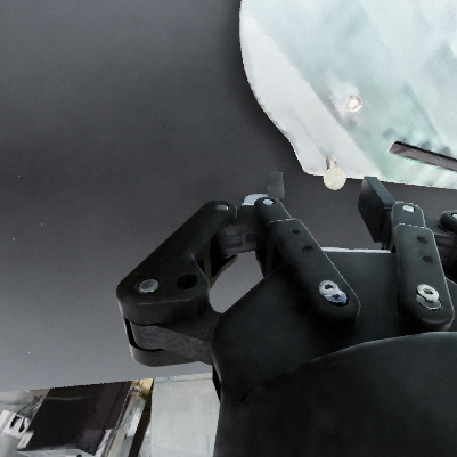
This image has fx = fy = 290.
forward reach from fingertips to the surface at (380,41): 2.2 cm
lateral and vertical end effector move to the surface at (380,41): Right 3.0 cm, then up 7.6 cm
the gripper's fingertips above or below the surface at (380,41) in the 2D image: Below
